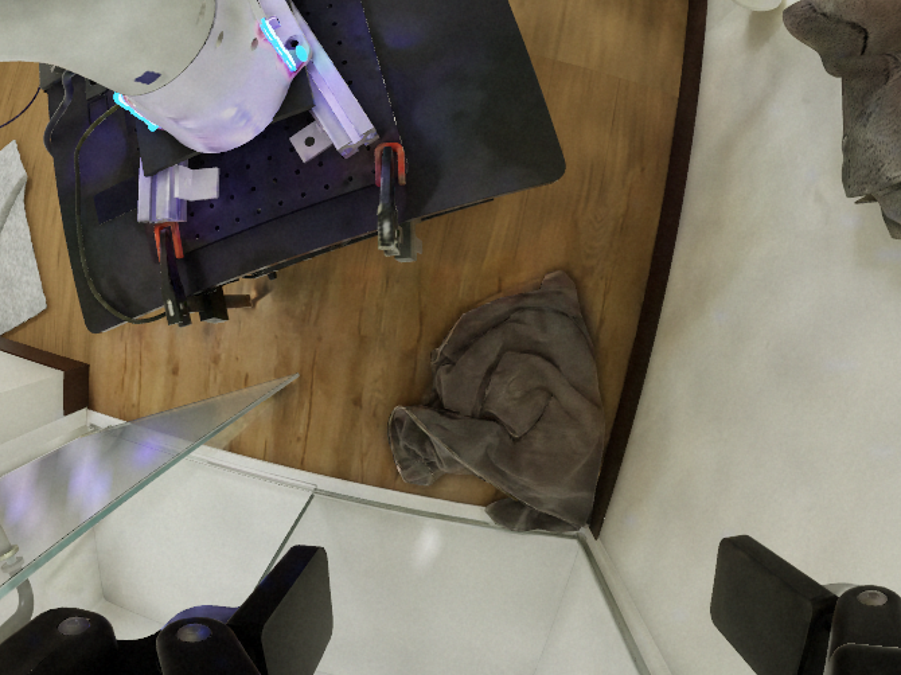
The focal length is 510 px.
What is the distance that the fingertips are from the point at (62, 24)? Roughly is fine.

33 cm

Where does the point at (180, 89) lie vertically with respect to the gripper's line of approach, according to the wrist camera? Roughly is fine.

Up 24 cm

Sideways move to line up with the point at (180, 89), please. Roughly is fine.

Left 23 cm

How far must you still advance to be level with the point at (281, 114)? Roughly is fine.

31 cm

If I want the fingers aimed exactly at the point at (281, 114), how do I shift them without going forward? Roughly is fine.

Left 19 cm / up 27 cm

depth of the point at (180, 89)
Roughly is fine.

30 cm

